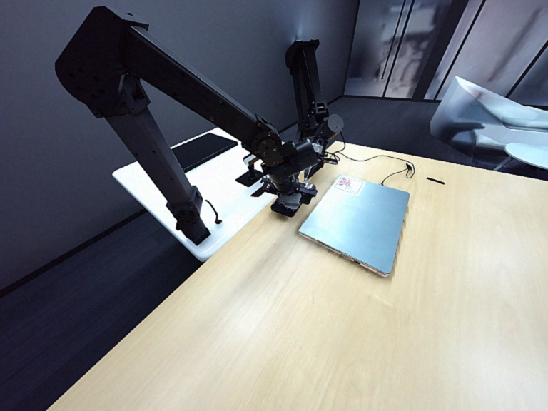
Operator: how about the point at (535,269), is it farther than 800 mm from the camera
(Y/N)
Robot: N
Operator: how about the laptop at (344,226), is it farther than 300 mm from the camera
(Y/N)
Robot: Y
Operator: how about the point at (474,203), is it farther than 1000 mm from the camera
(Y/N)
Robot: N
